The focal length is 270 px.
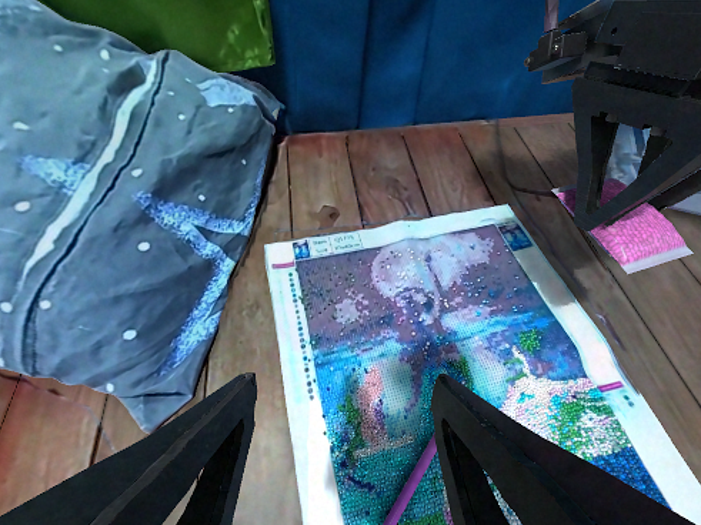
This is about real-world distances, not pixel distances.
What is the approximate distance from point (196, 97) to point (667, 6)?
0.34 metres

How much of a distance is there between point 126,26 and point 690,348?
65.6 centimetres

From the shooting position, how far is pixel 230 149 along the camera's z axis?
30.0cm

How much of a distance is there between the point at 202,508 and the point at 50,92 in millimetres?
349

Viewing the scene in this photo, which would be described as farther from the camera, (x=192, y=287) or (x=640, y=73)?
(x=192, y=287)

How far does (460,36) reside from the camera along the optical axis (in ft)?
1.15

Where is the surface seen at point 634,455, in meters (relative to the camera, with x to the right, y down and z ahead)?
(0.218, 0.153, 0.204)

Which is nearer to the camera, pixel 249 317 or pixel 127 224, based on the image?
pixel 127 224

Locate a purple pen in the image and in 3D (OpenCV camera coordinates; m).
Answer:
(424,464), at (0.054, 0.153, 0.188)

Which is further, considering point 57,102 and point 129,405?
point 57,102

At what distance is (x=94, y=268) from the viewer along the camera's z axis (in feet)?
0.64

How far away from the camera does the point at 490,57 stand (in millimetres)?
374

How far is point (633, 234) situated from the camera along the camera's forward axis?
169 millimetres

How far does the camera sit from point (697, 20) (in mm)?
110

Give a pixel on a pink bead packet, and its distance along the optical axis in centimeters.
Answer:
(648, 236), 16.8 centimeters

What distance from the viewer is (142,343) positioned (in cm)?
20.4

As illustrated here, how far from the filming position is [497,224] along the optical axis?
32.4 cm

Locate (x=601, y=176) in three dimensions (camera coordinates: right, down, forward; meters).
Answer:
(0.143, -0.046, 0.169)

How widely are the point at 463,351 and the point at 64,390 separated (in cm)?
35.6
